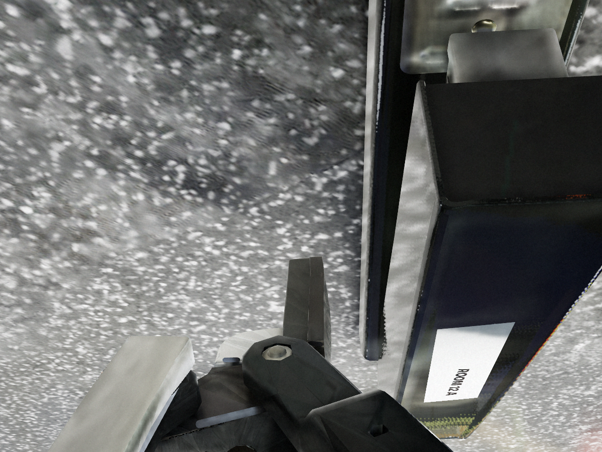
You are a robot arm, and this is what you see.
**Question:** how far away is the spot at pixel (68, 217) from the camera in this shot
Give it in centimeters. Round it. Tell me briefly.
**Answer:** Estimated at 20 cm.

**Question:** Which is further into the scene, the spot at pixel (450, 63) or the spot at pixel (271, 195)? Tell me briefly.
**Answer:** It's the spot at pixel (271, 195).

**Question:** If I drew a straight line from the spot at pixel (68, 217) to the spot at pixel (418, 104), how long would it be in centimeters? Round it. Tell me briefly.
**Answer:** I'd say 12 cm.

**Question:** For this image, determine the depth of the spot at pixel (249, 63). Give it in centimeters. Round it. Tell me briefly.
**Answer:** I'd say 15 cm.

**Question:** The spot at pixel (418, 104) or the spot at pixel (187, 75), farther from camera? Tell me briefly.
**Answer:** The farther one is the spot at pixel (187, 75).

